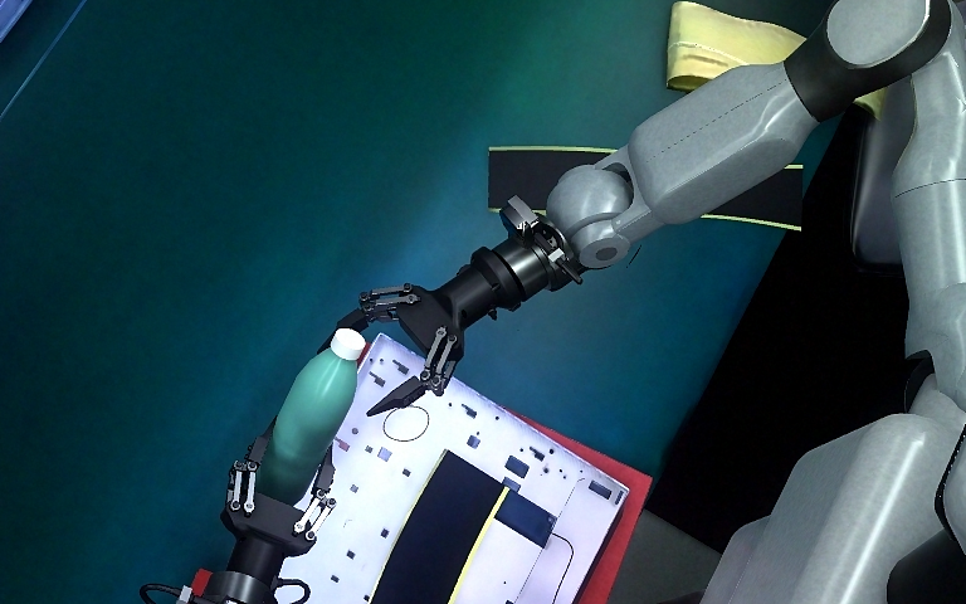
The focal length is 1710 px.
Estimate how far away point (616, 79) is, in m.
2.144
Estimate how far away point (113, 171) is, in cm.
196.6
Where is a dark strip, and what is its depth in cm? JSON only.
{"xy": [438, 522], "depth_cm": 186.6}
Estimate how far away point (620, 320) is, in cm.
206.0
